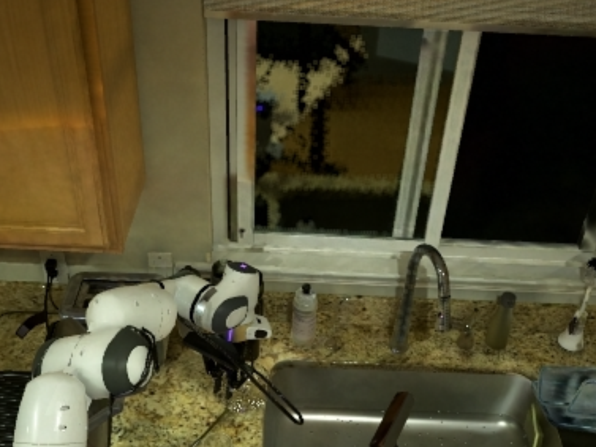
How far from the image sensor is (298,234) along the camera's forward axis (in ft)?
6.827

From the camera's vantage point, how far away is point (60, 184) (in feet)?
5.016

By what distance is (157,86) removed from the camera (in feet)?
5.720

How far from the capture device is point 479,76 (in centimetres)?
185.4

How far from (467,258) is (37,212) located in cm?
116.6

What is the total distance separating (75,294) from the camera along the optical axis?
1.933 meters

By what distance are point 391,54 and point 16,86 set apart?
849 mm

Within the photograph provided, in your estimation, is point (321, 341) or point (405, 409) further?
point (321, 341)

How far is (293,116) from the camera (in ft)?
6.140

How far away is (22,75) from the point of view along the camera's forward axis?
1.387 meters

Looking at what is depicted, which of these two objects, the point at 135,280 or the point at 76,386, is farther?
the point at 135,280

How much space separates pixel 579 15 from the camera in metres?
1.631

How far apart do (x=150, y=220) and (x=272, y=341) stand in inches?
19.16

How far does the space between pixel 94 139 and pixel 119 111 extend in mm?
131

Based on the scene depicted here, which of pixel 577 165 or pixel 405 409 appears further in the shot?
pixel 577 165

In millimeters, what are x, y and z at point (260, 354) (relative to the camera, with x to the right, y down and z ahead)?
(-106, 367, 2055)

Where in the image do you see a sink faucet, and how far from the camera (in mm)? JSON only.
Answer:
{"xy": [400, 343], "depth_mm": 2063}

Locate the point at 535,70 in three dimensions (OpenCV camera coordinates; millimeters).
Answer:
(594, -384, 1842)
